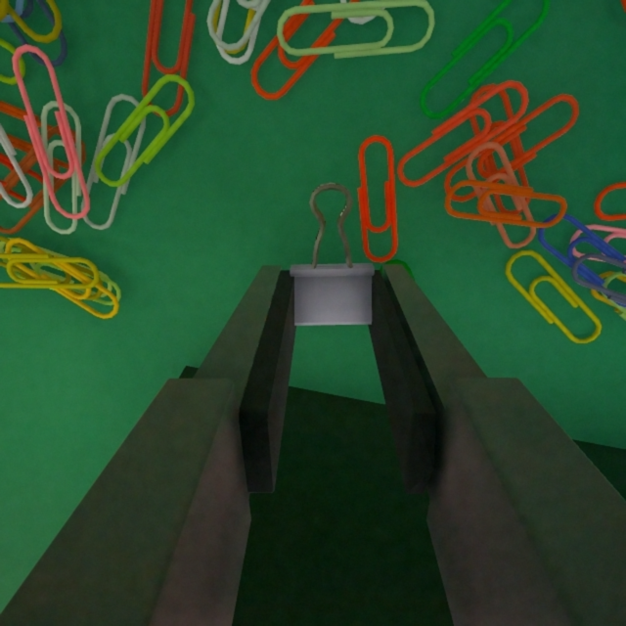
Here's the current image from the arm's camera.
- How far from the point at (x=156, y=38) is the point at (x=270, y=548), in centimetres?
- Estimated: 9.6 cm.
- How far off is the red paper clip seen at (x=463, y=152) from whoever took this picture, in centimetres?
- It's 7.9 cm away.
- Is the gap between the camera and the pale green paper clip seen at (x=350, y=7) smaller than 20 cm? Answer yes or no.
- Yes.
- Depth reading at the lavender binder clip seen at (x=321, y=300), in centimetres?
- 7.7 cm, roughly.
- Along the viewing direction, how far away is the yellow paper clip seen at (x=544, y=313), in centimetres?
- 9.5 cm from the camera.
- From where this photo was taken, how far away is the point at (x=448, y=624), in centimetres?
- Its depth is about 6.1 cm.
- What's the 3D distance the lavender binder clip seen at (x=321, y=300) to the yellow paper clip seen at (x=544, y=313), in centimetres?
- roughly 5.8 cm
